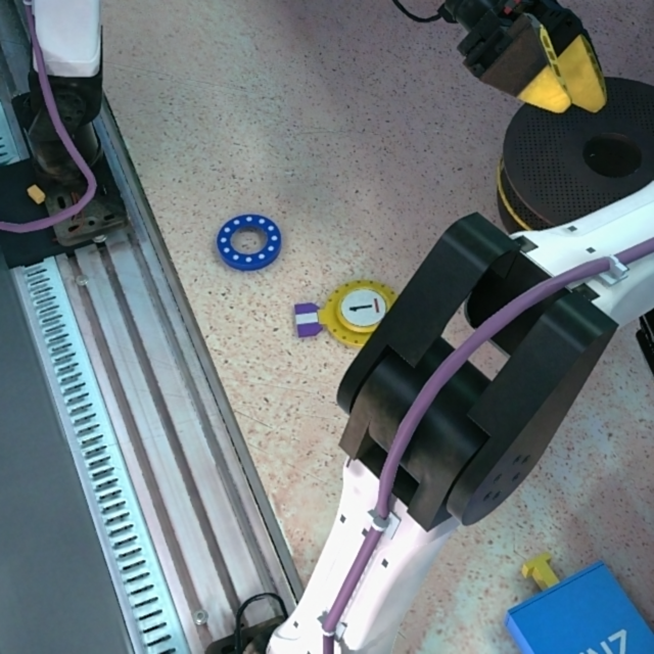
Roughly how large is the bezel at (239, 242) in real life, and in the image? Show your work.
Physical span ≈ 6.2 cm
Edge pixels: (216, 242), (281, 242)
Apparent span = 281 − 216 = 65 px
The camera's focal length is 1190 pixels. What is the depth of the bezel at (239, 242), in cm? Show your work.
Depth = focal length × physical span ÷ apparent span = 1190 × 6.2 ÷ 65 = 113.5 cm
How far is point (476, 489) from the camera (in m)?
0.554
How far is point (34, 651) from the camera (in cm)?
92.0
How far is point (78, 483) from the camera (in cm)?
99.7
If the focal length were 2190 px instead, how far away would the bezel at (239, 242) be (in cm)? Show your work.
Depth = focal length × physical span ÷ apparent span = 2190 × 6.2 ÷ 65 = 208.9 cm
